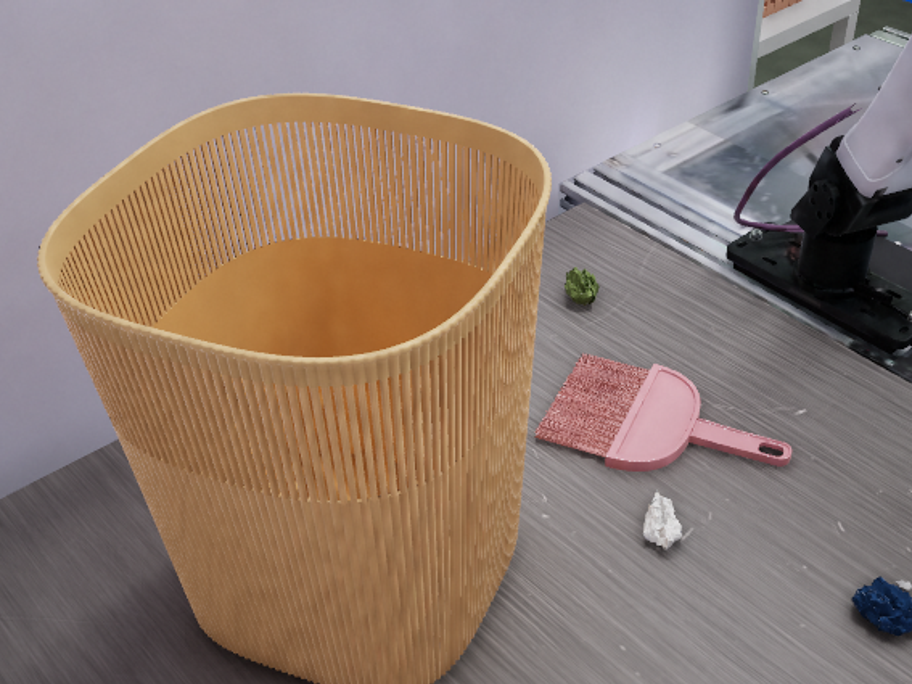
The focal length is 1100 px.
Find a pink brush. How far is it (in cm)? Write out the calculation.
Pixel: (595, 412)
Edge pixels: (552, 403), (763, 436)
Span in pixels = sqrt((763 - 552)^2 + (436 - 403)^2) = 214 px
True span: about 17.2 cm
Depth = focal length * true span / span in pixels = 1100 * 17.2 / 214 = 88.4 cm
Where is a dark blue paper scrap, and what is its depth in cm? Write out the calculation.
Pixel: (869, 599)
Edge pixels: (867, 585), (911, 630)
Span in pixels = sqrt((911 - 867)^2 + (630 - 585)^2) = 63 px
True span: about 4.1 cm
Depth = focal length * true span / span in pixels = 1100 * 4.1 / 63 = 71.6 cm
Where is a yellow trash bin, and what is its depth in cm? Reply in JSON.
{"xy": [234, 485], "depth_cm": 57.9}
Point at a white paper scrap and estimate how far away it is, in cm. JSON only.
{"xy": [663, 523], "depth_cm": 80.1}
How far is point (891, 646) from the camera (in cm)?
73.2
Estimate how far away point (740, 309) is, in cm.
101.6
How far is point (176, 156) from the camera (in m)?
0.67
